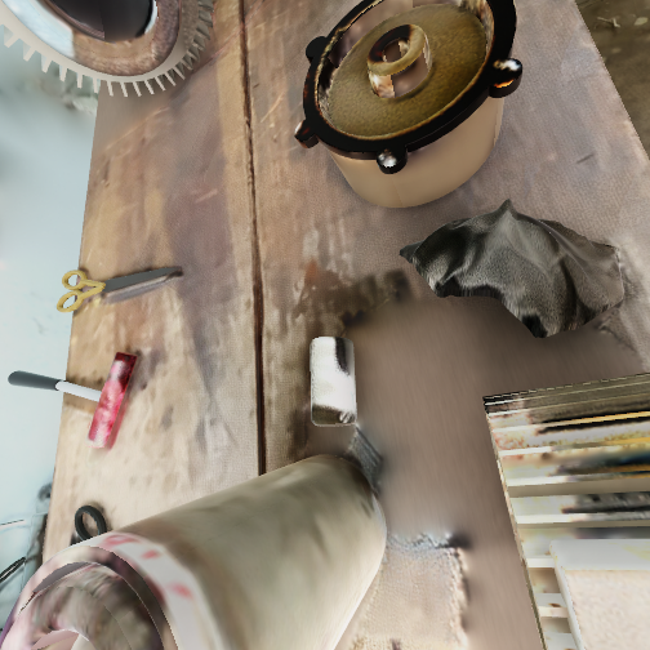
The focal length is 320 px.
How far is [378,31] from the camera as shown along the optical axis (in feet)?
1.007

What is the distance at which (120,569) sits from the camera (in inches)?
5.07

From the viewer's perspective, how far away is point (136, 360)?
476 millimetres

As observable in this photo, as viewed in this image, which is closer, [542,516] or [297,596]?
[542,516]

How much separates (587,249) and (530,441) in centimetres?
19.6

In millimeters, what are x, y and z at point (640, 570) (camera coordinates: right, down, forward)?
(95, 73, 87)

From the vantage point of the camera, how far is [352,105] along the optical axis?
30.2cm

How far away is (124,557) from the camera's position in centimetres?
13.1

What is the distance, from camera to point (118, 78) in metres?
0.555

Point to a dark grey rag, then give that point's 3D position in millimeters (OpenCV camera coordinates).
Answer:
(550, 258), at (169, -49, 221)

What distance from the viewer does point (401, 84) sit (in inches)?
10.62

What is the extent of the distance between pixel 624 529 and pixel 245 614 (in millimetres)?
152

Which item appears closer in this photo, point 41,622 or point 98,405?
point 41,622

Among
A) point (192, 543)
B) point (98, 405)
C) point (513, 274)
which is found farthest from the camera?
point (98, 405)

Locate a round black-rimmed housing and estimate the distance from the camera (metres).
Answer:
(448,53), 0.267 metres

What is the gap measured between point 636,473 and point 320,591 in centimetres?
16.3

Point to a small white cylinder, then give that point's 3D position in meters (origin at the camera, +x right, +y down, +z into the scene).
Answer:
(338,366), at (0.018, 0.039, 0.296)

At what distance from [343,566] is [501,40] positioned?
392 mm

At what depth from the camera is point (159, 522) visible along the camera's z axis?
0.159 metres

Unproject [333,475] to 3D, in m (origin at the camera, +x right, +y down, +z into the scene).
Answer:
(0.012, 0.127, 0.271)
